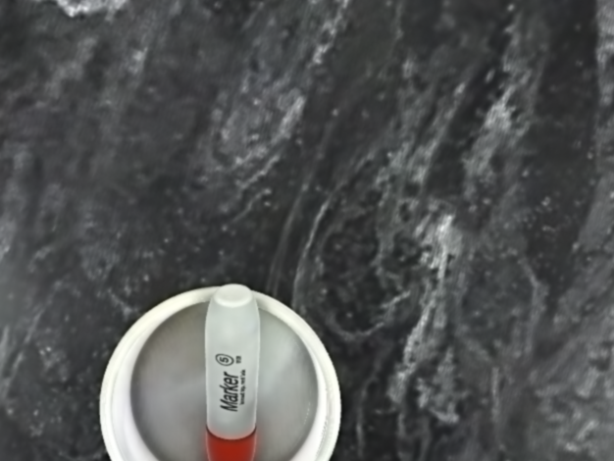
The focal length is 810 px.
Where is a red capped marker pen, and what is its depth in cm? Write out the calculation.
Location: (235, 352)
Opposite edges: (205, 361), (258, 361)
Apparent span = 258 - 205 = 53 px
True span: about 2.0 cm
Depth = focal length * true span / apparent span = 810 * 2.0 / 53 = 30.6 cm
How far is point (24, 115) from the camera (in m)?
0.40
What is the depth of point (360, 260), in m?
0.40
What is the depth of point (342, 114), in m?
0.40
